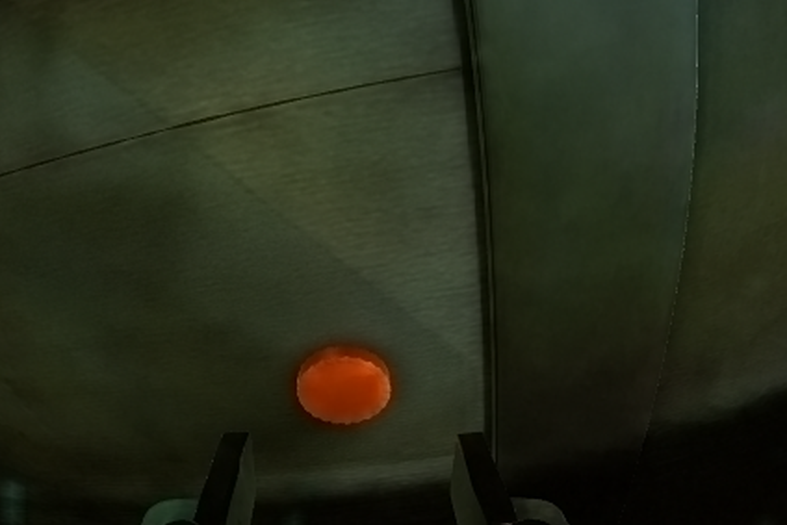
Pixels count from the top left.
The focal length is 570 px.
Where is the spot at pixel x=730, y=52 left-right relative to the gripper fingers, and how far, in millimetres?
Estimate: 116 millimetres to the right.
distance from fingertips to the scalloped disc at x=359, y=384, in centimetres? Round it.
approx 4 centimetres
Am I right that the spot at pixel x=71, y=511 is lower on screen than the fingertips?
Yes.
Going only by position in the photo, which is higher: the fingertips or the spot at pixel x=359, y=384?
In the photo, the spot at pixel x=359, y=384 appears higher than the fingertips.
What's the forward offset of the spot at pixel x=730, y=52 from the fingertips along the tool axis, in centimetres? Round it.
Something like 2 centimetres.
